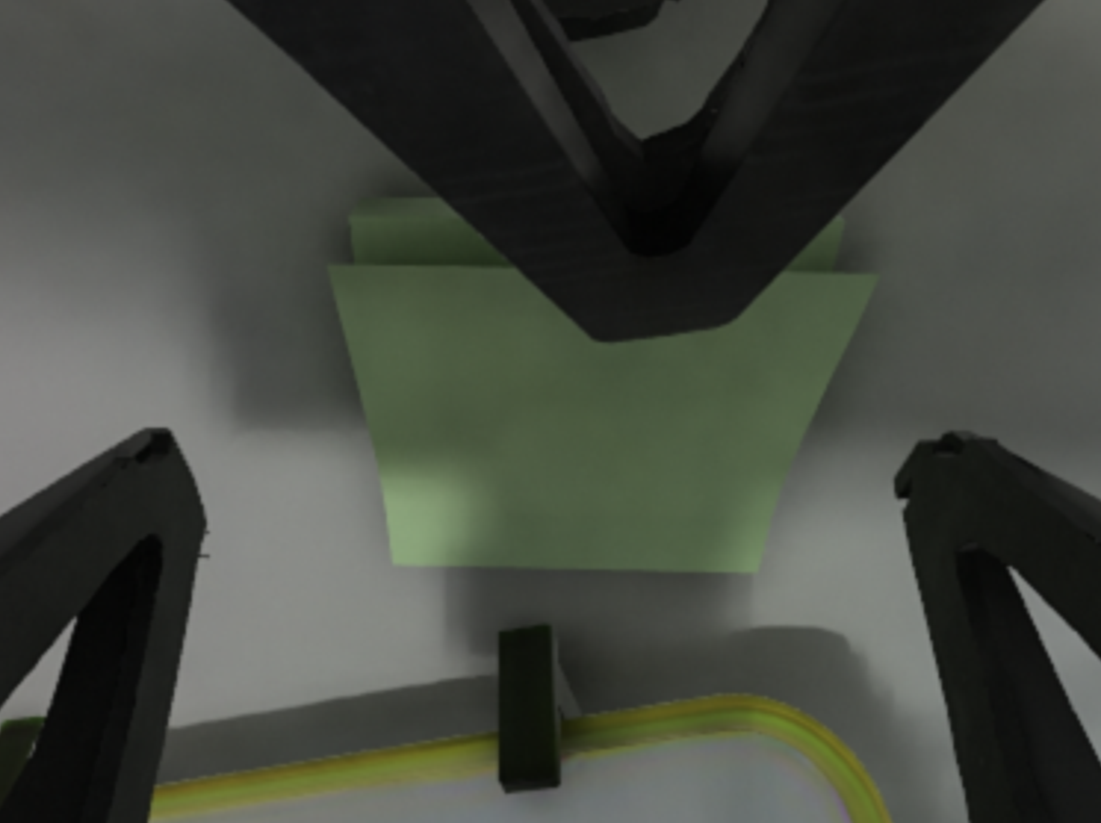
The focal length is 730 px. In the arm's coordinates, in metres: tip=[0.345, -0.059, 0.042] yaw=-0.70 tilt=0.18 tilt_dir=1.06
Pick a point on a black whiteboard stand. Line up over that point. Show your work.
Black whiteboard stand: at (547, 691)
Going straight down, the gripper lands at: (551, 355)
Gap right in the image: about 0.001 m
Gap up in the image: about -0.090 m
Image right, in the arm's axes = (cos(yaw), sin(yaw)) = (cos(-0.70), sin(-0.70)) = (0.765, -0.644)
Image up, in the arm's axes = (-sin(yaw), cos(yaw)) = (0.644, 0.765)
Move = gap right * image right + gap up * image up = 0.001 * (0.765, -0.644) + (-0.090) * (0.644, 0.765) = (-0.057, -0.069) m
Goal = tip + move = (0.345, -0.059) + (-0.057, -0.069) = (0.288, -0.128) m
Length of the move = sqrt((-0.057)^2 + (-0.069)^2) = 0.089 m
Lined up already (within 0.02 m)? 0.089 >= 0.02, so no
